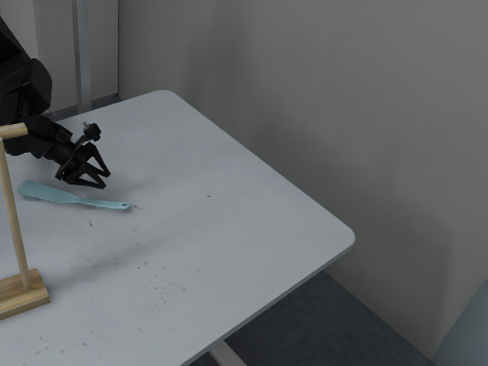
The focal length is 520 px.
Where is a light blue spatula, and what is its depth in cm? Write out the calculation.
Location: (36, 189)
Edge pixels: (19, 185), (126, 210)
Apparent size = √((126 − 19)² + (210 − 185)²) = 110 px
Physical size ≈ 25.7 cm
Distance = focal length × physical size / apparent size = 520 × 25.7 / 110 = 121.5 cm
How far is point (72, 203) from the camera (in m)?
1.217
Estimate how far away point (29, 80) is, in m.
1.193
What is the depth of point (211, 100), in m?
2.381
